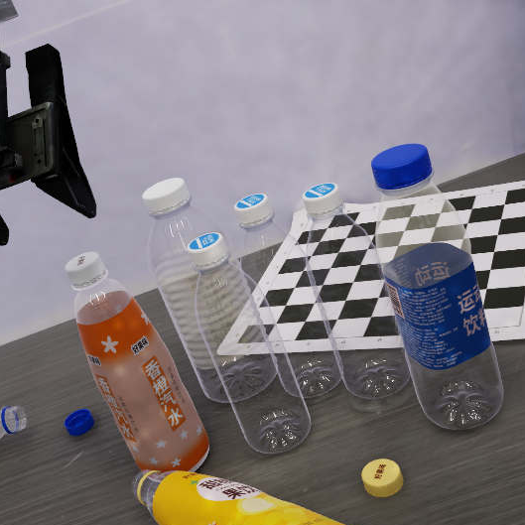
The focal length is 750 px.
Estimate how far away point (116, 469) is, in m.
0.726
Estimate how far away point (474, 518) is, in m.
0.527
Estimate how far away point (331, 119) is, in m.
1.002
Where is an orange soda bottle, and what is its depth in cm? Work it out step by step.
Position in the image: (140, 358)
Edges: (101, 394), (172, 358)
Size in pixels = √((172 − 101)² + (394 − 358)²) = 80 px
Physical size ≈ 6.9 cm
Depth = focal length × physical size ÷ size in pixels = 750 × 6.9 ÷ 80 = 64.7 cm
